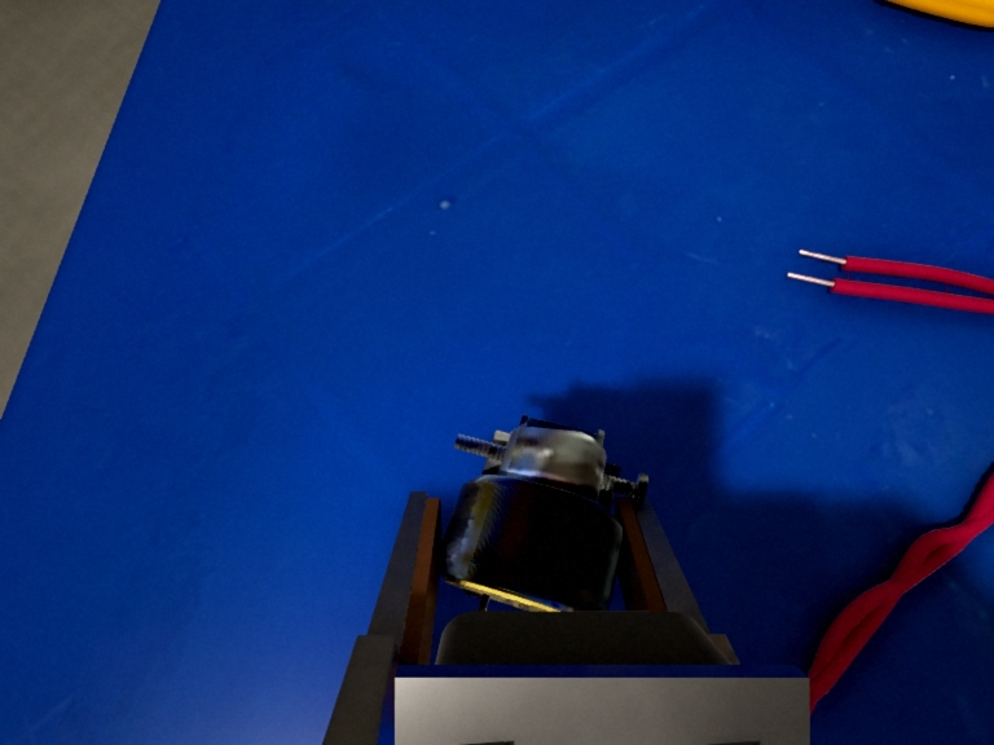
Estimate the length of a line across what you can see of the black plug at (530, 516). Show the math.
Real size ≈ 3.5 cm
Edges: (455, 504), (622, 531)
Apparent size = √((622 - 455)² + (531 - 504)²) = 169 px
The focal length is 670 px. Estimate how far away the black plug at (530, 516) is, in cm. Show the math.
Depth = focal length × real size / apparent size = 670 × 3.5 / 169 = 13.9 cm
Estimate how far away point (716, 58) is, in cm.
27.3
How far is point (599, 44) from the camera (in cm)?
27.6
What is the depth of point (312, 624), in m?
0.196
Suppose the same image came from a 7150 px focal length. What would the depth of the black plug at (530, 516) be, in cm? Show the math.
Depth = focal length × real size / apparent size = 7150 × 3.5 / 169 = 148.1 cm
